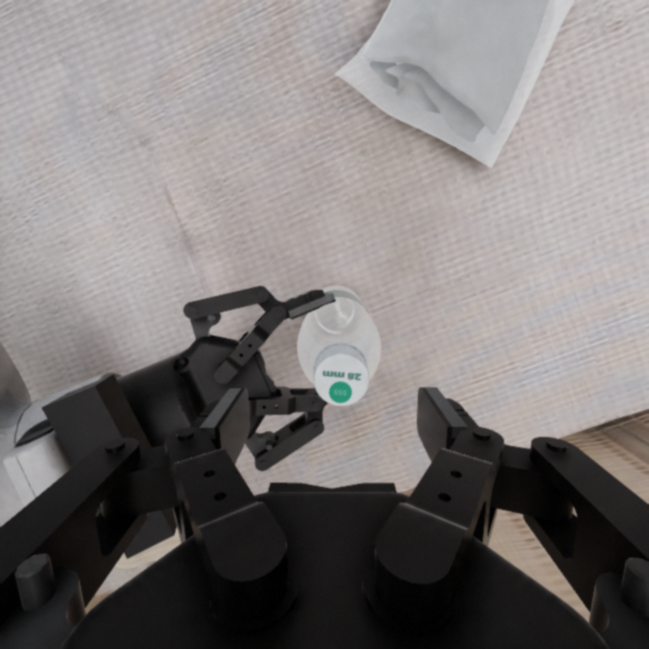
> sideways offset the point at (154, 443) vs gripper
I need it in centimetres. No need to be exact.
11 centimetres to the left
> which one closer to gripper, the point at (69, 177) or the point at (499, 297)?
The point at (499, 297)
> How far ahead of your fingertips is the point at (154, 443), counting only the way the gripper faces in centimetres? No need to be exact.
5 centimetres
